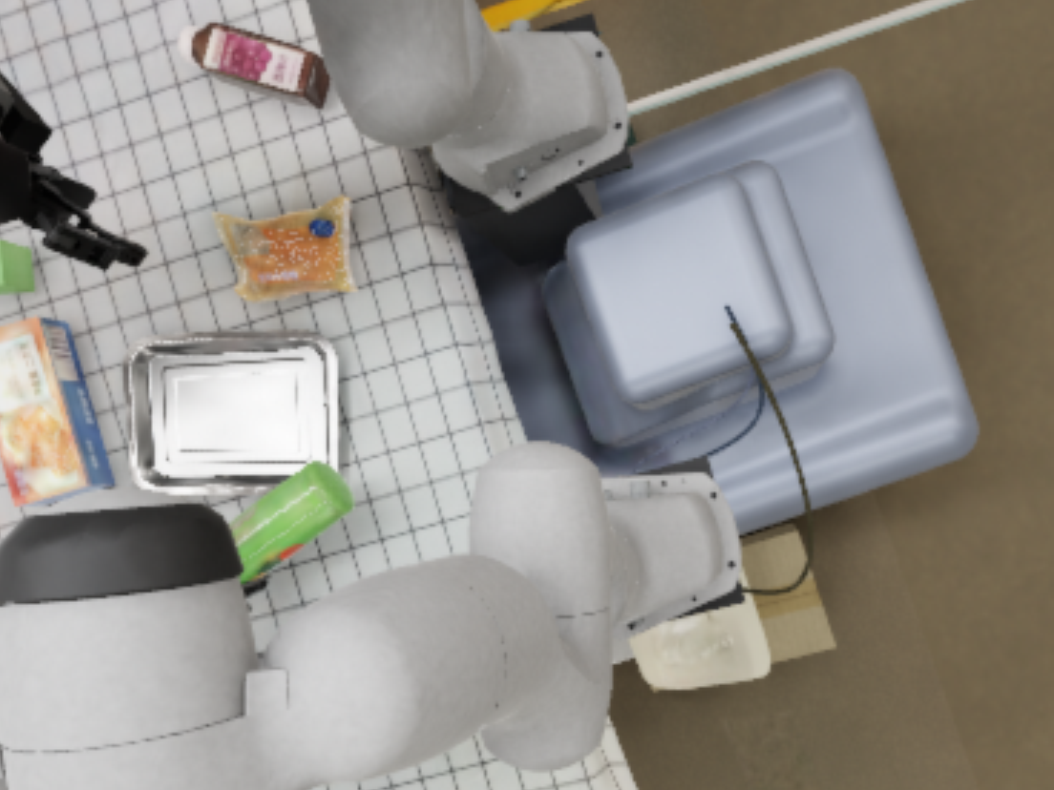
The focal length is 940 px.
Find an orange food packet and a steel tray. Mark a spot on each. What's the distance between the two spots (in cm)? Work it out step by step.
Orange food packet: at (316, 239), depth: about 105.2 cm
Steel tray: at (227, 430), depth: about 109.6 cm
Gap across the image: about 24.3 cm
Depth gap = 109.6 - 105.2 = 4.4 cm
Total distance = sqrt(gap across the image^2 + depth gap^2) = sqrt(24.3^2 + 4.4^2) = 24.7 cm
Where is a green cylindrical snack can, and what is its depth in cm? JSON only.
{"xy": [307, 508], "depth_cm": 97.1}
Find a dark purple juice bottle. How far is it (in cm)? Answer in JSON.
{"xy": [264, 72], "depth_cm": 101.5}
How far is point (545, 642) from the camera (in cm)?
59.5
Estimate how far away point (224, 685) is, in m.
0.433
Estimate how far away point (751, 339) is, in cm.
100.8
